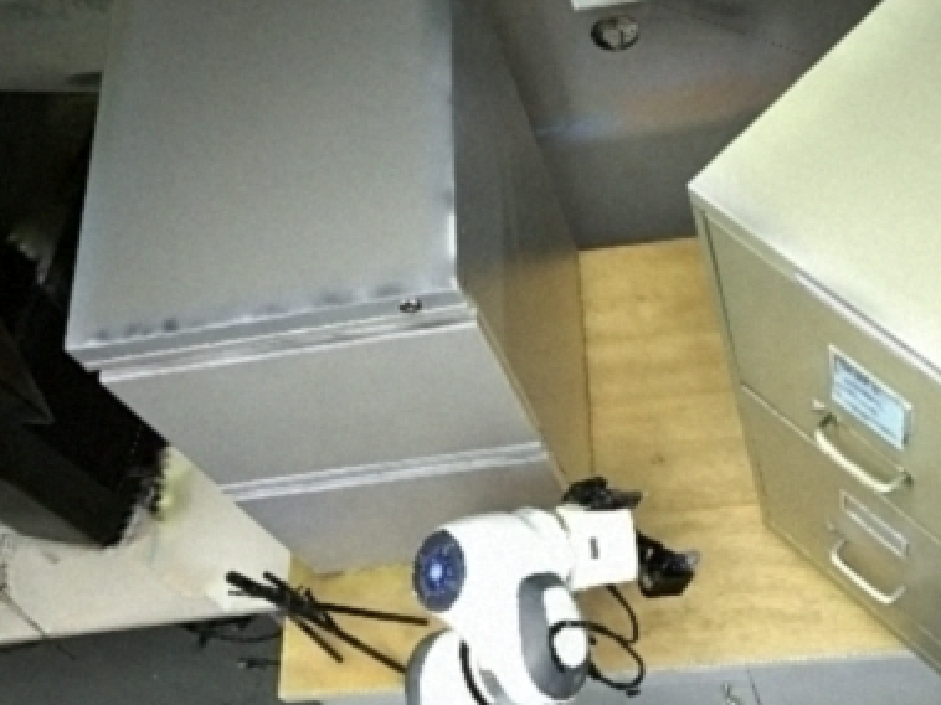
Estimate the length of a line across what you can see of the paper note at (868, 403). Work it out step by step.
True size ≈ 7.2 cm
Opposite edges: (834, 376), (900, 429)
Apparent size = √((900 − 834)² + (429 − 376)²) = 85 px
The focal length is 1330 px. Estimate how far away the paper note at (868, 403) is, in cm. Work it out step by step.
Depth = focal length × true size ÷ apparent size = 1330 × 7.2 ÷ 85 = 112.7 cm
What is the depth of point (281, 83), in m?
1.33
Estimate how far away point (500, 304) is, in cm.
136.6
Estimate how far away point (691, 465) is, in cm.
180.8
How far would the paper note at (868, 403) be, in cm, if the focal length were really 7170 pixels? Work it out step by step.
Depth = focal length × true size ÷ apparent size = 7170 × 7.2 ÷ 85 = 607.3 cm
